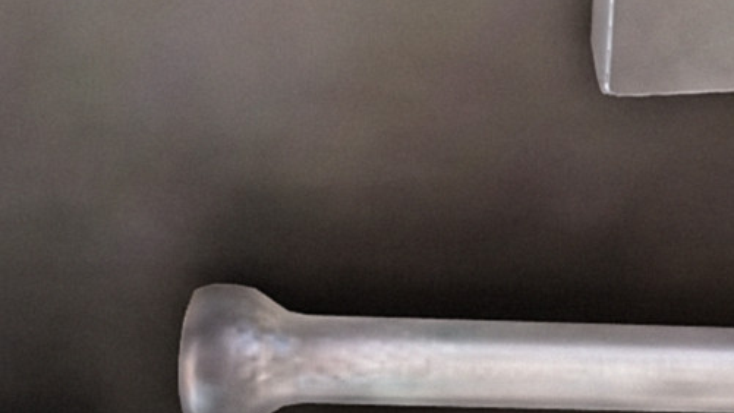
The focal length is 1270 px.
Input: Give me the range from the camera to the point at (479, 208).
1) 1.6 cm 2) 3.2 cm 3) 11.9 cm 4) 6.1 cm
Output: 3
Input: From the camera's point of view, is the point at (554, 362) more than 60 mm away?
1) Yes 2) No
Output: 1
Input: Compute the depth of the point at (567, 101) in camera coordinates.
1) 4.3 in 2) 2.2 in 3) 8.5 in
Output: 1
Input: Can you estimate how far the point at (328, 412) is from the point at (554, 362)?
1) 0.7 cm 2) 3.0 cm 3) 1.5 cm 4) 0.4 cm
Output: 2
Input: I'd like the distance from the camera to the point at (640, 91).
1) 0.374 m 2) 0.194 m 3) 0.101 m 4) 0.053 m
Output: 3
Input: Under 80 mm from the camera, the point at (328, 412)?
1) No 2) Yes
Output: 1
